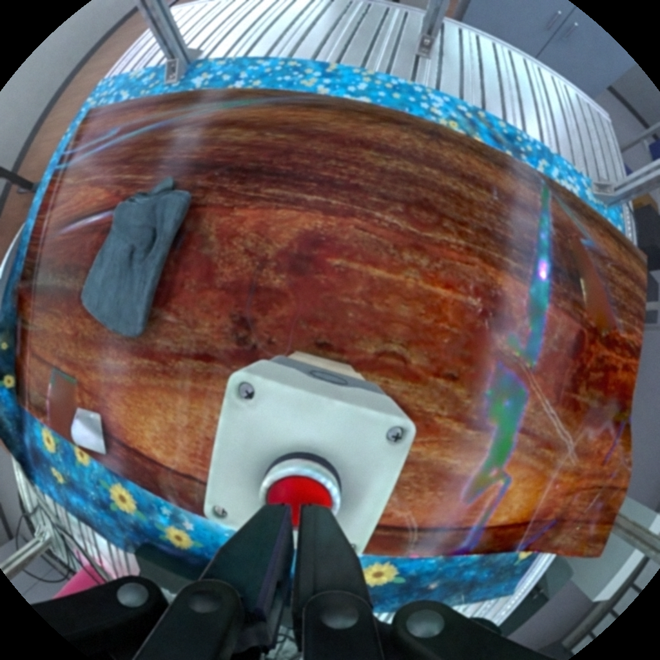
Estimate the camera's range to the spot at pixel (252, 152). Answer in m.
Roughly 0.294 metres from the viewpoint.
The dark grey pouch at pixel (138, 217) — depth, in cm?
It's roughly 27.1 centimetres from the lens.
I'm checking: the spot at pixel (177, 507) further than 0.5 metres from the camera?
no
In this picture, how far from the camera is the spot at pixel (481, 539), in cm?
It's roughly 29.8 centimetres from the lens.
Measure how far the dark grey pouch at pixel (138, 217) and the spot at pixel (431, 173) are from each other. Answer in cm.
36.8 centimetres
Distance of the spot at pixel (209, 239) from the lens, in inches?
Around 11.5 inches.
